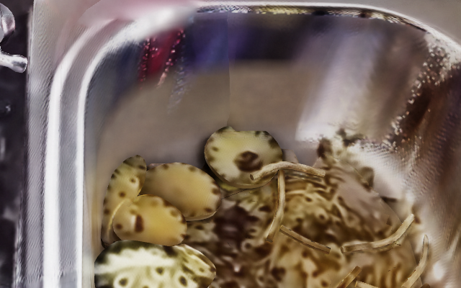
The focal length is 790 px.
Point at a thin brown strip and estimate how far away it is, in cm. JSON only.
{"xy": [284, 230], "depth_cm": 63.4}
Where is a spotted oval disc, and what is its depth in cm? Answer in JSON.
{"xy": [247, 148], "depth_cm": 68.0}
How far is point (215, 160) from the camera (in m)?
0.67
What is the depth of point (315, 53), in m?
0.63
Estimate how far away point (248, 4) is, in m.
0.59
